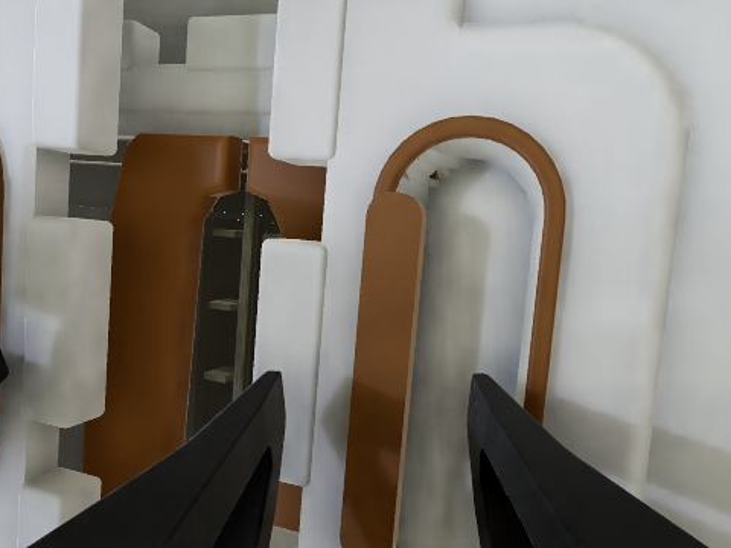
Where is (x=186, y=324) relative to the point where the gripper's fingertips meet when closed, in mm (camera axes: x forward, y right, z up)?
(60, -58, 9)

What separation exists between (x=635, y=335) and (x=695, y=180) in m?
0.031

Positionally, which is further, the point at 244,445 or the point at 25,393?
the point at 25,393

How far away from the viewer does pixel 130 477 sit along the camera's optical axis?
0.181m

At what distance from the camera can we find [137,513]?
62mm

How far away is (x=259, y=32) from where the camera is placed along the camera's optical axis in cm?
16.6

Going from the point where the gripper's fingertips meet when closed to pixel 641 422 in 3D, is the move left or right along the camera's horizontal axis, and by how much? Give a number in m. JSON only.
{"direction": "right", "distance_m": 0.050}

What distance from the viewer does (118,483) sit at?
182mm

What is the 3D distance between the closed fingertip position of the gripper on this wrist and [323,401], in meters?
0.015

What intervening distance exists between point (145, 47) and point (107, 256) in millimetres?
78

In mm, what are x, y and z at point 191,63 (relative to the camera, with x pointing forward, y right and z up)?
(175, -54, 66)

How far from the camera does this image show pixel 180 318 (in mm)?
172

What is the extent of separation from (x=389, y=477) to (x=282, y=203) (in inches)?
3.15

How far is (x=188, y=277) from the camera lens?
0.563 feet

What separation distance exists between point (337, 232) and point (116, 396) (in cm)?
10.7

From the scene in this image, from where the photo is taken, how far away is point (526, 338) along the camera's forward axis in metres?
0.115

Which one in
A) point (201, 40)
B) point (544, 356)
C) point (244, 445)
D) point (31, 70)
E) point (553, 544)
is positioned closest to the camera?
point (553, 544)

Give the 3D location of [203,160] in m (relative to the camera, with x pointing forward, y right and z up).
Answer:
(0.165, -0.048, 0.034)

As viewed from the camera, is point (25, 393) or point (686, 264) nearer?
point (686, 264)

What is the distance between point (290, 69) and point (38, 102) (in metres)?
0.073

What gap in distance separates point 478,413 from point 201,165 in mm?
111

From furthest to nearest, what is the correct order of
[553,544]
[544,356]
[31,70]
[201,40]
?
[201,40] → [31,70] → [544,356] → [553,544]

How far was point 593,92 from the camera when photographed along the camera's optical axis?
102 mm

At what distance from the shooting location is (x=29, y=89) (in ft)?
0.488

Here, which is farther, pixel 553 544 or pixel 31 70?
pixel 31 70

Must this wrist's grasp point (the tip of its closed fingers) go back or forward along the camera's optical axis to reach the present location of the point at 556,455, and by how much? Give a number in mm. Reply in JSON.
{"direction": "back", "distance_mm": 39}

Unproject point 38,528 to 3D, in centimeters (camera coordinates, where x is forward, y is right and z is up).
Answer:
(15.4, -8.9, -7.0)
